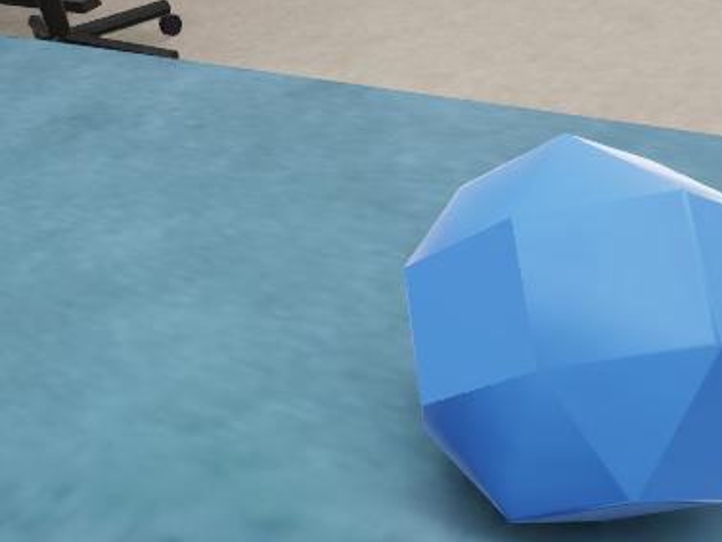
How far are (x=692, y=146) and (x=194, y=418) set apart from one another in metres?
0.168

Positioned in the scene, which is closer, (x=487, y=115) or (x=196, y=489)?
(x=196, y=489)

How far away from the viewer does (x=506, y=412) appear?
0.501 feet

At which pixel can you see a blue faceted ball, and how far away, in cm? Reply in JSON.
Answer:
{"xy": [663, 330], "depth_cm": 14.3}

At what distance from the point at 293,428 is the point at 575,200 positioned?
0.301 feet

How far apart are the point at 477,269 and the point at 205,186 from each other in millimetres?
171

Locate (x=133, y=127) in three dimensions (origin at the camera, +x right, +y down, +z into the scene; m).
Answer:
(-0.085, -0.053, 0.355)

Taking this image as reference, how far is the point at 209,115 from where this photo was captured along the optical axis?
0.353m

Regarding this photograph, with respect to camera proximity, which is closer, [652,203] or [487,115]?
[652,203]

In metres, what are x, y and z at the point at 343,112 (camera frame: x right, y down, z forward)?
(-0.006, -0.056, 0.340)

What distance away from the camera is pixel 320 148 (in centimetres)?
32.1

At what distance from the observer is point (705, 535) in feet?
0.581

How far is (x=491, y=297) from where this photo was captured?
15.3 centimetres

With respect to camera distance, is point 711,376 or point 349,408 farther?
point 349,408

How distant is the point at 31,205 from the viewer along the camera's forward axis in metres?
0.317

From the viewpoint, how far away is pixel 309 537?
0.621 ft

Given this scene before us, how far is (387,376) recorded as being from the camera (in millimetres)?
225

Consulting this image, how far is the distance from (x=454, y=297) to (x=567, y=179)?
27mm
